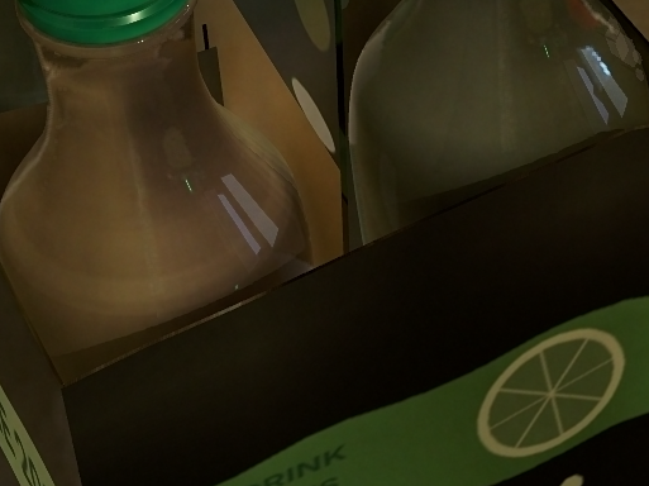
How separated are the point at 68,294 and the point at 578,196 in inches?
3.09

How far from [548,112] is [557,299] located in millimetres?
33

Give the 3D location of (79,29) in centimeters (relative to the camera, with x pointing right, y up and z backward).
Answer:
(-3.3, 2.9, -35.3)

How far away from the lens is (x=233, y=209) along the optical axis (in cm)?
38.3

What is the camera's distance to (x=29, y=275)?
1.269ft

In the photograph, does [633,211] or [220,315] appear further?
[633,211]

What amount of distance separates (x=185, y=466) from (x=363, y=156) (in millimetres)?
57

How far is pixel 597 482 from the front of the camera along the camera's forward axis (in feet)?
1.482

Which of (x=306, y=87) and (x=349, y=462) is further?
(x=349, y=462)

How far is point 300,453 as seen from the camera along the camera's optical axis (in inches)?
15.95

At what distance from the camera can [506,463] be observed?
0.435 m

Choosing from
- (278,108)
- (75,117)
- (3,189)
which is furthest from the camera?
(3,189)

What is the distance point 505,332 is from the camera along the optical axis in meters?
0.409

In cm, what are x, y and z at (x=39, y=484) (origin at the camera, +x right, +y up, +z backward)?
(-4.7, -4.0, -43.0)

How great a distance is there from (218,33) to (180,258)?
53mm

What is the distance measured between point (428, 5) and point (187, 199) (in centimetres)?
4.8

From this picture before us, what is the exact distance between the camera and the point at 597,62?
39.8 cm

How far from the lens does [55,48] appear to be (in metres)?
0.358

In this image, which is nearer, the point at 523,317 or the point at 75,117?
the point at 75,117

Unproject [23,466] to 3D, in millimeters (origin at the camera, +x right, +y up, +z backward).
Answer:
(-51, -38, -441)

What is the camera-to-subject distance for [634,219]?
1.328 ft

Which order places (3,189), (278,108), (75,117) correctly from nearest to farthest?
(75,117), (278,108), (3,189)

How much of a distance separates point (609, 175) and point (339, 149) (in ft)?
0.149
